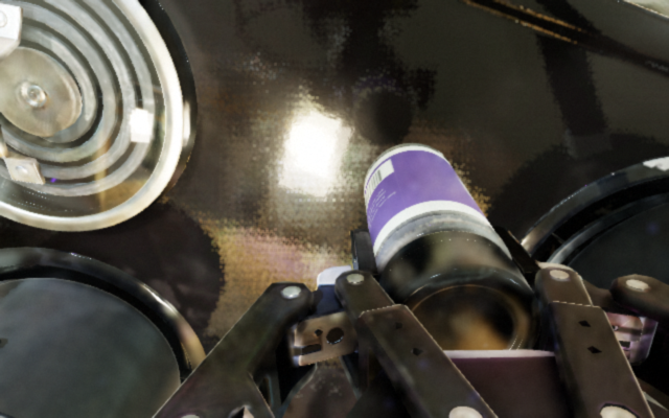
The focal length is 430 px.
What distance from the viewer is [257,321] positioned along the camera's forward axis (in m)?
0.105

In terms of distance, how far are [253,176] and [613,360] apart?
9.30 inches

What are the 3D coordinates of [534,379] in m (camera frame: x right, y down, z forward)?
(0.041, 0.035, 0.088)

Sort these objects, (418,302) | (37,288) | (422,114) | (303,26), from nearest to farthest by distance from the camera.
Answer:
1. (418,302)
2. (303,26)
3. (422,114)
4. (37,288)

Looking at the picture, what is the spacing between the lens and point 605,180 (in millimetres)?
281

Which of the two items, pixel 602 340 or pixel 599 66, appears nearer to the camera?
pixel 602 340

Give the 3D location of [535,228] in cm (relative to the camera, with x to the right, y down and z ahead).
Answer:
(14.0, 1.3, 29.7)

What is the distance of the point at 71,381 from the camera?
247 millimetres

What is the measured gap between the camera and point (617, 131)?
0.270 meters

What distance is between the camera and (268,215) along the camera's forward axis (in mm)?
299

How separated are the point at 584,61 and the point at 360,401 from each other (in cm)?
25.3

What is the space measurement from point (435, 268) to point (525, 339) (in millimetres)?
35

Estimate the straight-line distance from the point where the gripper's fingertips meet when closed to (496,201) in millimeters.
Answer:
144

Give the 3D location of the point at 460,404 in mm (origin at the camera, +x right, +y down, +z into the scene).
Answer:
(22, 34, 73)

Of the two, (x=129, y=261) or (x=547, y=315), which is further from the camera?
(x=129, y=261)

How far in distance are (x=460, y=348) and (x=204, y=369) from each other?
2.80 inches

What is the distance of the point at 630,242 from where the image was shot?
0.839 ft

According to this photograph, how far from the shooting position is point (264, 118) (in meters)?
0.269

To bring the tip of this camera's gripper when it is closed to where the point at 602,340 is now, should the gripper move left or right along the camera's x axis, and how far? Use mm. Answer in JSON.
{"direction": "right", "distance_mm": 19}

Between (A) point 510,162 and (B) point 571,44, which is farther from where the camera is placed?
(A) point 510,162

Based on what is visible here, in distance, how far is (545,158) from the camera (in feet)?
0.912

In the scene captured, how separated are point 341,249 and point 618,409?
24.3 centimetres

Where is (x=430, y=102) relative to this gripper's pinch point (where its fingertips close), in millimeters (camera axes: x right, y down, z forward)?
(23, -81, 93)

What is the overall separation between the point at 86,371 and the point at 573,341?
10.63 inches

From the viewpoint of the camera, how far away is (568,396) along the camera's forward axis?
0.259 ft

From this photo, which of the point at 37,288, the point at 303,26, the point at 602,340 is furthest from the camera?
the point at 37,288

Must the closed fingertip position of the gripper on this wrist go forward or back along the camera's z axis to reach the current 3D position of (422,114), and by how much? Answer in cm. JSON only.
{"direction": "forward", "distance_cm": 9.6}
